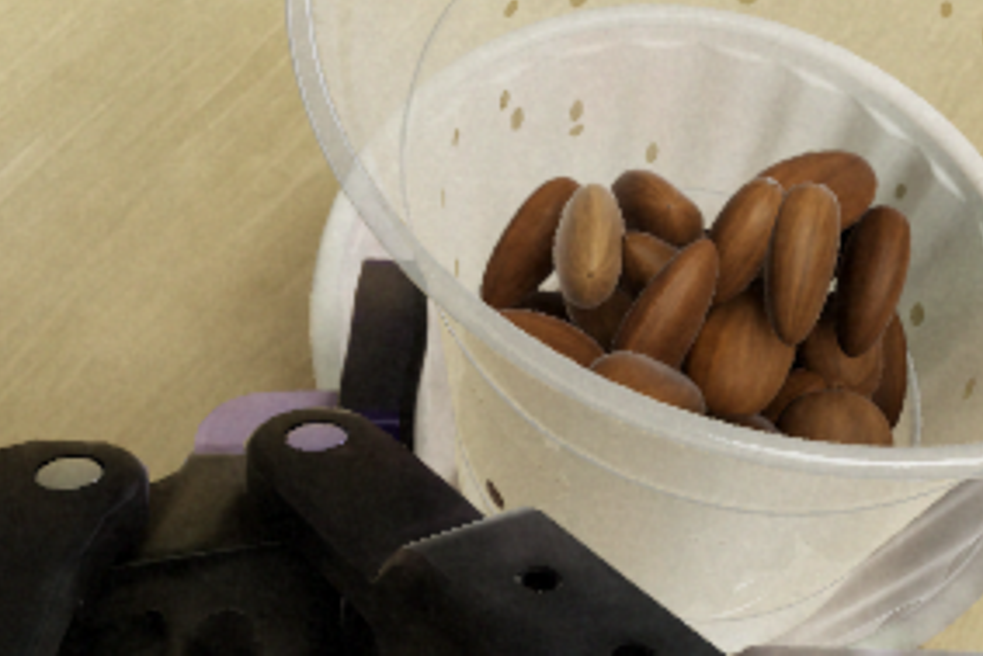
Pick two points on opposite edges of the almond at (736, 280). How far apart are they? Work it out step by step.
Physical size: about 1.9 cm
Opposite edges: (684, 249), (812, 325)
Size in pixels = sqrt((812 - 684)^2 + (325 - 249)^2) = 149 px
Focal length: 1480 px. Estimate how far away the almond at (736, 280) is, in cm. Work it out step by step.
Depth = focal length * physical size / size in pixels = 1480 * 1.9 / 149 = 18.9 cm
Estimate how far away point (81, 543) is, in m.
0.10
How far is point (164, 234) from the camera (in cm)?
32.0
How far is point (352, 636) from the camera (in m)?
0.12
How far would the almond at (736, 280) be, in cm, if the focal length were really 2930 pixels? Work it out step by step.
Depth = focal length * physical size / size in pixels = 2930 * 1.9 / 149 = 37.4 cm
